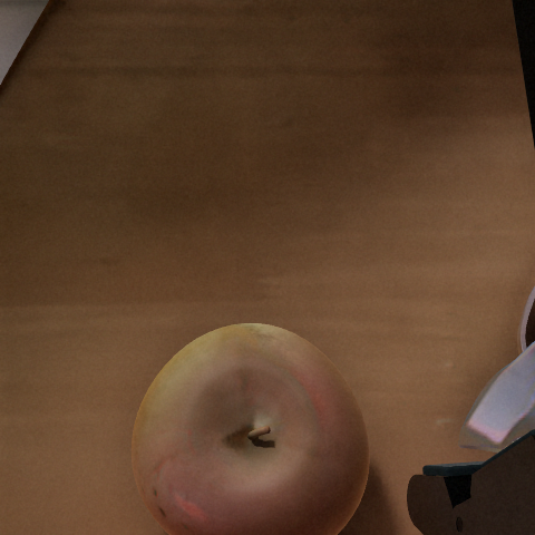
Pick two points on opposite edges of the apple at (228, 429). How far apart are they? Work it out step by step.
Physical size ≈ 7.2 cm
Edge pixels: (133, 429), (366, 429)
Size in pixels = 366 - 133 = 233 px
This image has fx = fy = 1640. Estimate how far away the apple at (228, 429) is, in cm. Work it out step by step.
Distance from the camera = focal length * physical size / size in pixels = 1640 * 7.2 / 233 = 50.7 cm
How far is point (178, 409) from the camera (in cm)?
49.6
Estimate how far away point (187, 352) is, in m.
0.51
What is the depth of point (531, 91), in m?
0.36
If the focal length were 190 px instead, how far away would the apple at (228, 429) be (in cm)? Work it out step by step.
Distance from the camera = focal length * physical size / size in pixels = 190 * 7.2 / 233 = 5.9 cm
